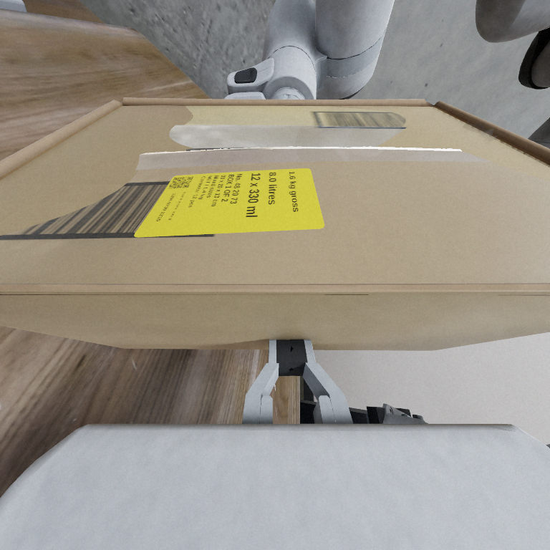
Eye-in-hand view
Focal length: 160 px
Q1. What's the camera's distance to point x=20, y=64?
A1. 10 in.

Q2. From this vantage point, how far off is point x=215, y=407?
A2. 9 in.

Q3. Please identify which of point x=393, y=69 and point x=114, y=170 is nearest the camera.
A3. Point x=114, y=170.

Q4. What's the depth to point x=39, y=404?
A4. 6 in.

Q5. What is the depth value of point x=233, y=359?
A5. 11 in.

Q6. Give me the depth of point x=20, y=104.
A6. 9 in.

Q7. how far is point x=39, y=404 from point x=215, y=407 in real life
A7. 7 in.

